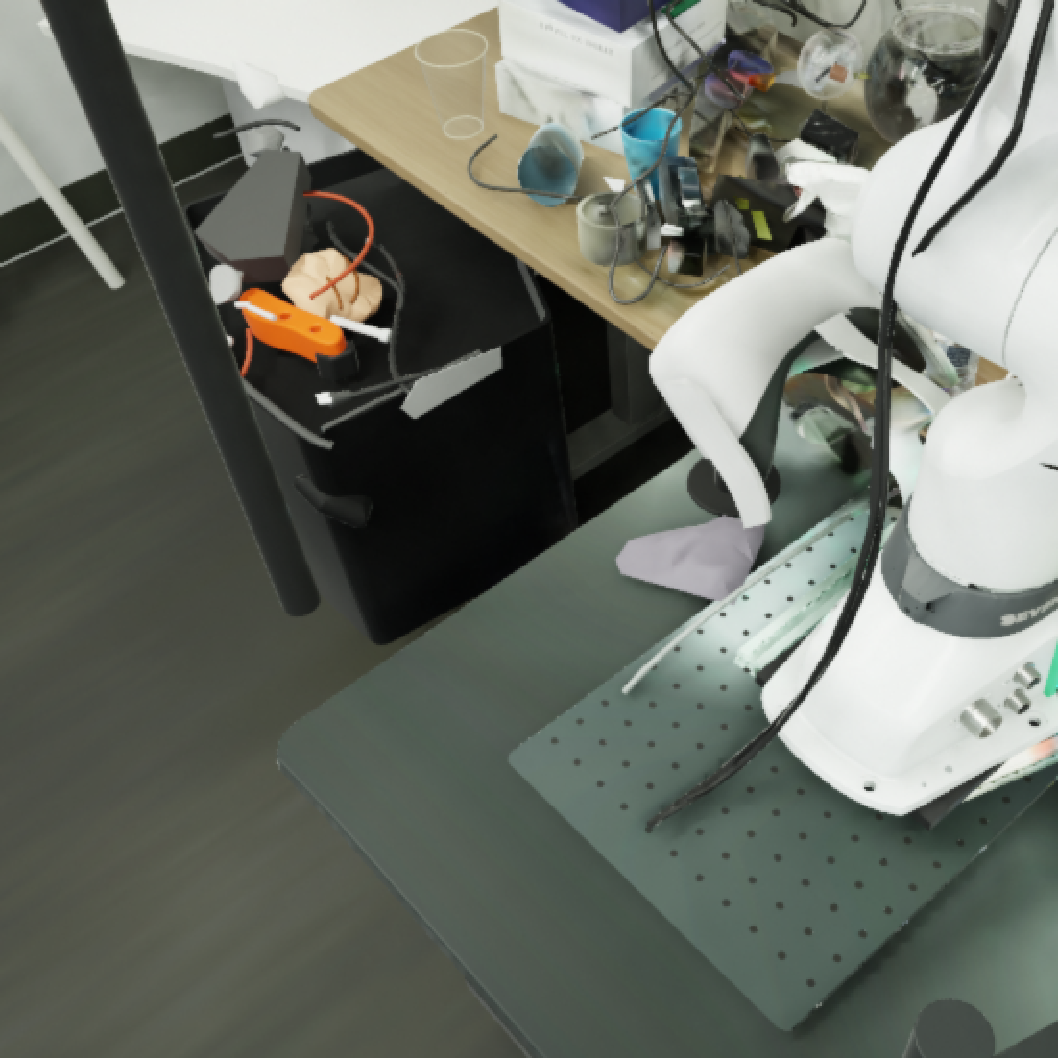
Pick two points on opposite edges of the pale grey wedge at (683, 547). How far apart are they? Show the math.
Actual size: about 10.3 cm
Opposite edges: (640, 537), (752, 565)
Size in pixels = sqrt((752 - 640)^2 + (565 - 537)^2) = 115 px
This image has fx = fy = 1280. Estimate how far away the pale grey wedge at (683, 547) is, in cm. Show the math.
Distance = focal length * actual size / size in pixels = 1280 * 10.3 / 115 = 114.6 cm
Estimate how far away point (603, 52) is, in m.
1.625
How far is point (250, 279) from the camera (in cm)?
181.7
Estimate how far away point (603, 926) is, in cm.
88.3
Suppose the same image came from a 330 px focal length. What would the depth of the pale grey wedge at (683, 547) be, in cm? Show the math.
Distance = focal length * actual size / size in pixels = 330 * 10.3 / 115 = 29.6 cm
